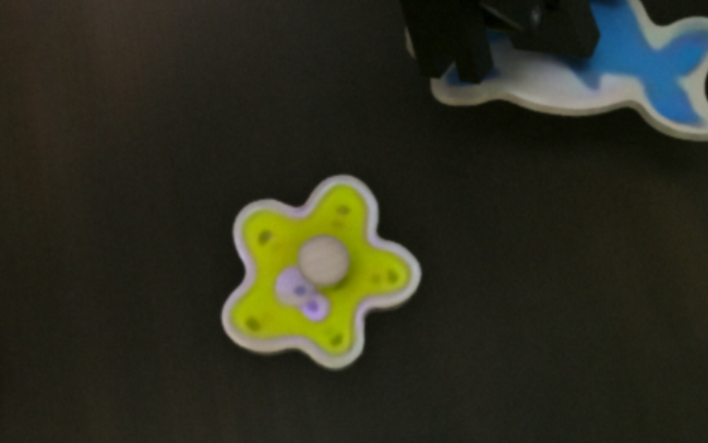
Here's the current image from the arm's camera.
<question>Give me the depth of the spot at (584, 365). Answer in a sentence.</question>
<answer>It's 250 mm away.</answer>
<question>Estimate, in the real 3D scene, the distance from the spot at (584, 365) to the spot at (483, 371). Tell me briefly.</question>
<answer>Close to 25 mm.</answer>
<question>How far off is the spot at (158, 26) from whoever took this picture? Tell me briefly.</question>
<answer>Approximately 286 mm.</answer>
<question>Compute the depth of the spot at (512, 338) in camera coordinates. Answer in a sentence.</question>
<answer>The camera is 253 mm from the spot at (512, 338).</answer>
